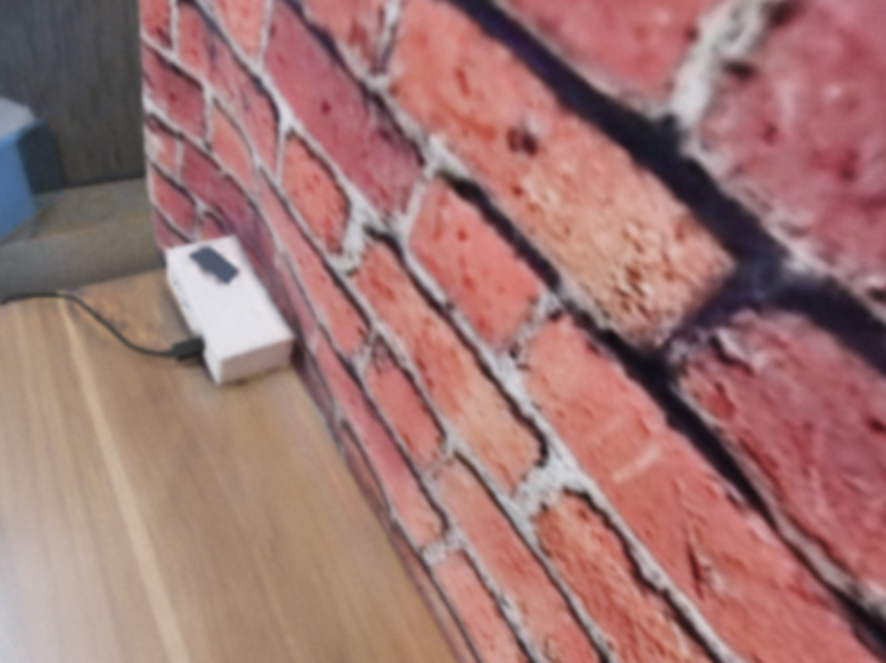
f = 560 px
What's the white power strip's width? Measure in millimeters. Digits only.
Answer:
79
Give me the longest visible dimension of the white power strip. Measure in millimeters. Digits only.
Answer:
143
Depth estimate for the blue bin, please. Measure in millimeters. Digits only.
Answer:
1574
